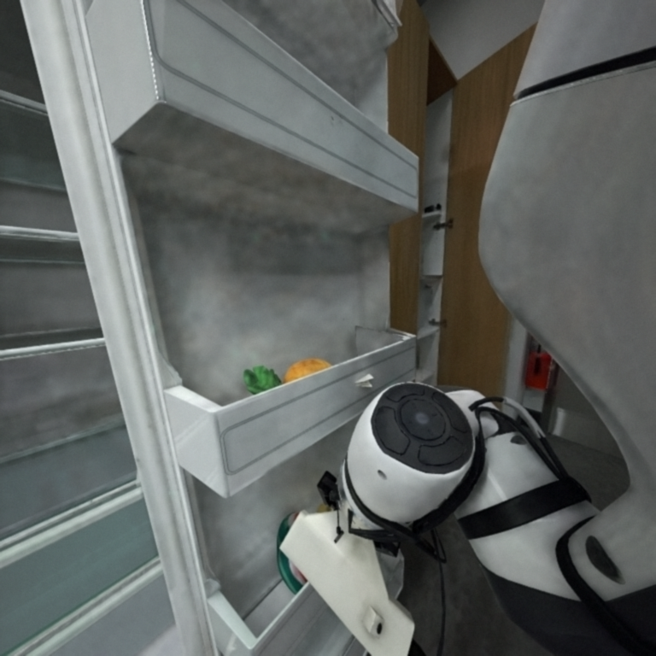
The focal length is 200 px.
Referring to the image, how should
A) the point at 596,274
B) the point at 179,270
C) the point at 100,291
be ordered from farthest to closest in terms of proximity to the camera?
the point at 179,270 → the point at 100,291 → the point at 596,274

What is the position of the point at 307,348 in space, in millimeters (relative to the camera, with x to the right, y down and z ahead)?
(-45, 47, 457)

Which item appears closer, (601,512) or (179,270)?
(601,512)

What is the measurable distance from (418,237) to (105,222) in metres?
1.10

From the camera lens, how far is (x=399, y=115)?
0.82 metres

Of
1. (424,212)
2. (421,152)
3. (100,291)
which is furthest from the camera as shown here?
(424,212)

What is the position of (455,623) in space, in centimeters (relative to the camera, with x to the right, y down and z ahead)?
(40.7, 94.3, 64.9)

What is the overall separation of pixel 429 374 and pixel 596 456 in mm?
1043

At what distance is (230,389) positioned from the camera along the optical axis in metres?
0.36

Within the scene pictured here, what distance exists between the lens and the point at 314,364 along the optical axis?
0.29 meters

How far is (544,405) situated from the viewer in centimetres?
141.5

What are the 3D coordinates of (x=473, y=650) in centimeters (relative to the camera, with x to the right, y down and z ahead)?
(42.9, 95.1, 60.1)

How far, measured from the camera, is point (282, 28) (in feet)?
1.17

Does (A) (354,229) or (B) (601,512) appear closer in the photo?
(B) (601,512)

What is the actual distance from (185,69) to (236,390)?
37.4 centimetres

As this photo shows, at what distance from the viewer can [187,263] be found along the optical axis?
301mm

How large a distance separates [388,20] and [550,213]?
59.8 centimetres

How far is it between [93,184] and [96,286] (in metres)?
0.12

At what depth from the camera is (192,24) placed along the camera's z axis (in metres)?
0.15

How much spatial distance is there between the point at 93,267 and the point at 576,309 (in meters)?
0.41

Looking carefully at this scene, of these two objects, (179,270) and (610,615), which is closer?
(610,615)

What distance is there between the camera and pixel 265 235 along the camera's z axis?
37.2 centimetres

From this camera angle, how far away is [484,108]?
106.0 centimetres
